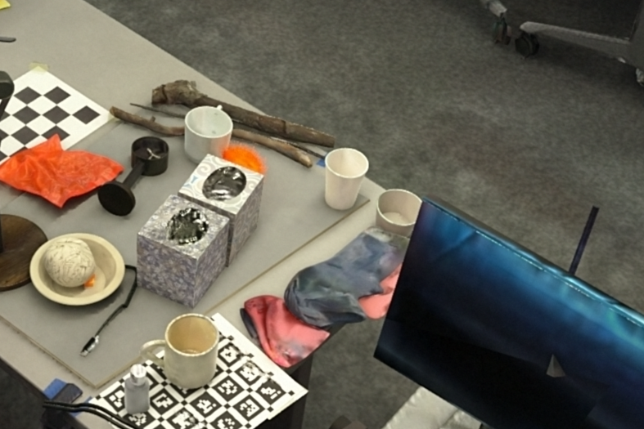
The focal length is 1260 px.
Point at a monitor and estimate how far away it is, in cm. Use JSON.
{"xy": [523, 390], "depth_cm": 175.7}
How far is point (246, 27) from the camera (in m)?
3.881
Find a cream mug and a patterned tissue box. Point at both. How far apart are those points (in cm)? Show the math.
Cream mug: pixel (182, 335), depth ≈ 205.6 cm
Patterned tissue box: pixel (168, 245), depth ≈ 206.6 cm
Gap in the image plane ≈ 14.8 cm
Depth gap = 206.6 - 205.6 = 1.0 cm
Straight-line distance = sqrt(gap in the image plane^2 + depth gap^2) = sqrt(14.8^2 + 1.0^2) = 14.8 cm
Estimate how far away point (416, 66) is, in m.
3.821
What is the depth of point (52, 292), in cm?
209.9
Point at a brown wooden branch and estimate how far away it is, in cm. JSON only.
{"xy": [180, 87], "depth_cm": 247.2}
